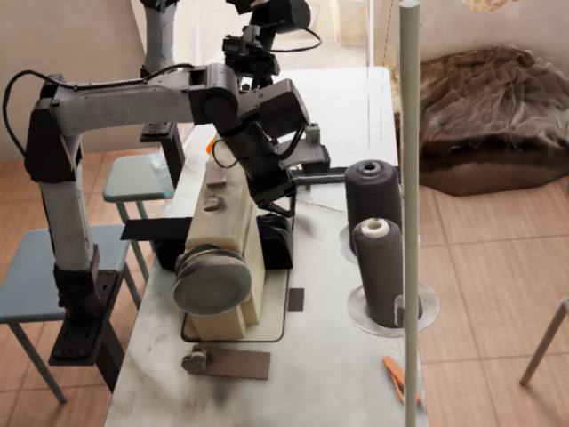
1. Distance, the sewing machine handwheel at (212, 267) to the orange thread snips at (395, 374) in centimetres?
About 34.6 cm, straight-line.
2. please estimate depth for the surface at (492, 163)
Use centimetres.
Estimated at 239.4 cm.
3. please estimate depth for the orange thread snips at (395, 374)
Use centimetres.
The depth is 96.9 cm.
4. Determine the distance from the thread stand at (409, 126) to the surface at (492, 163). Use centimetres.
That's roughly 198.2 cm.
